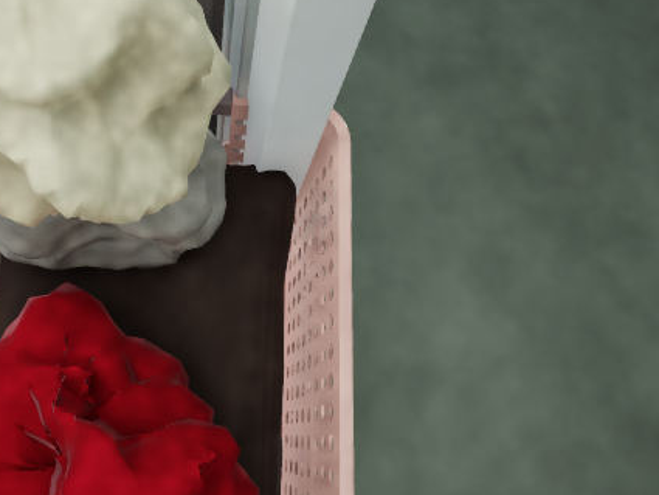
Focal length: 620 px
depth of point (x=331, y=219)
Answer in a sentence. Answer: I'd estimate 33.5 cm.
I'm trying to tell which is farther from the camera, the red garment at pixel (x=79, y=410) or point (x=72, y=238). Answer in a sentence. Answer: The more distant is point (x=72, y=238).
From the red garment at pixel (x=79, y=410), how far is point (x=16, y=455)? Tell me briefly. Answer: About 2.5 cm, straight-line.
nearer the camera? point (x=174, y=396) or point (x=120, y=92)
Answer in a sentence. Answer: The closer one is point (x=120, y=92).
What's the camera's distance to point (x=276, y=453)? Answer in a sentence. Answer: I'd say 30.0 cm.
